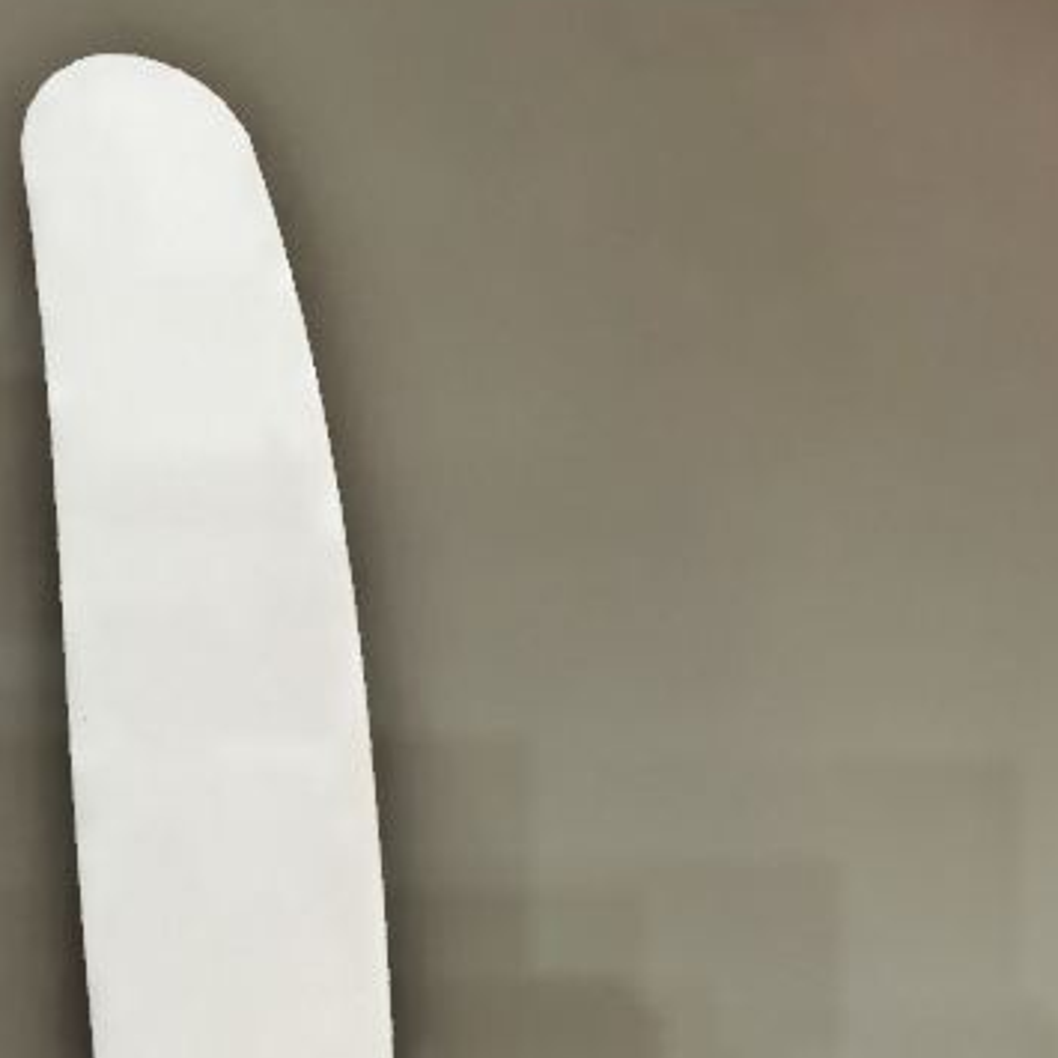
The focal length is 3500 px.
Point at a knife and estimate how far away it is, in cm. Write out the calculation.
Position in the image: (219, 478)
Opposite edges: (80, 879), (381, 855)
Apparent span = sqrt((381 - 80)^2 + (879 - 855)^2) = 302 px
True span: about 1.7 cm
Distance = focal length * true span / apparent span = 3500 * 1.7 / 302 = 19.7 cm
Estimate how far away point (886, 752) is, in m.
0.203
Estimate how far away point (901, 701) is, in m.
0.204
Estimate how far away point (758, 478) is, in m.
0.207
